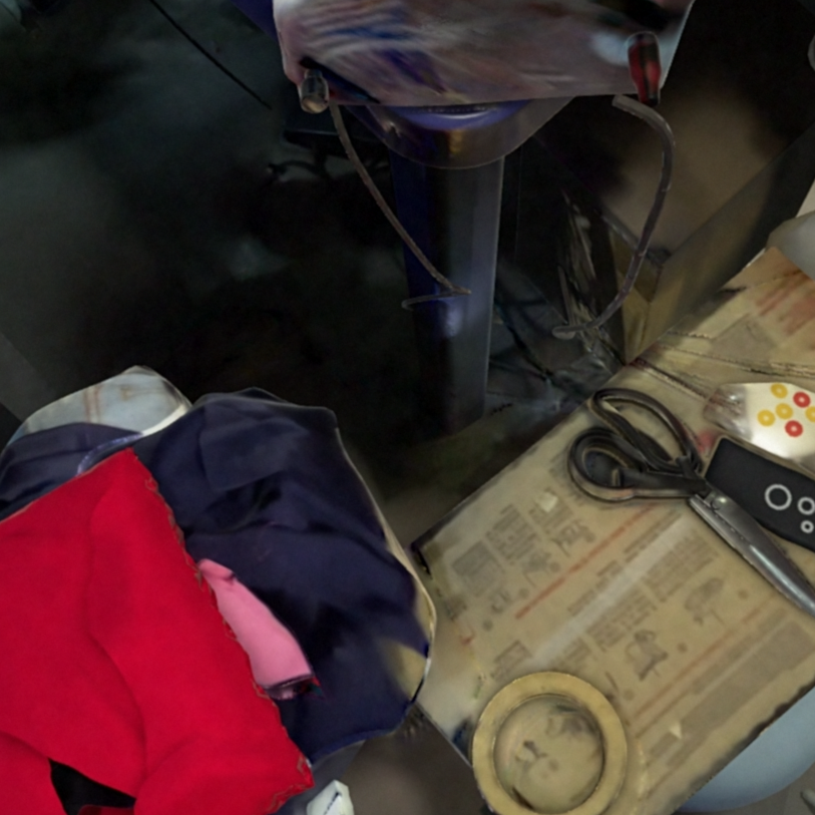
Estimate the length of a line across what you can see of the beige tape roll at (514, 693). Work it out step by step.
Physical span ≈ 10.5 cm
Opposite edges: (472, 755), (626, 755)
Apparent span = 626 - 472 = 154 px
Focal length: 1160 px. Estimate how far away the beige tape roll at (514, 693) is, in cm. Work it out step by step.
Depth = focal length × physical span / apparent span = 1160 × 10.5 / 154 = 79.1 cm
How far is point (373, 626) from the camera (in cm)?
73.5
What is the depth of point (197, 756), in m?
0.639
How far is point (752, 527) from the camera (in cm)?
84.1
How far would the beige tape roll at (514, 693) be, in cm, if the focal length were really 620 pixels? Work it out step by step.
Depth = focal length × physical span / apparent span = 620 × 10.5 / 154 = 42.3 cm
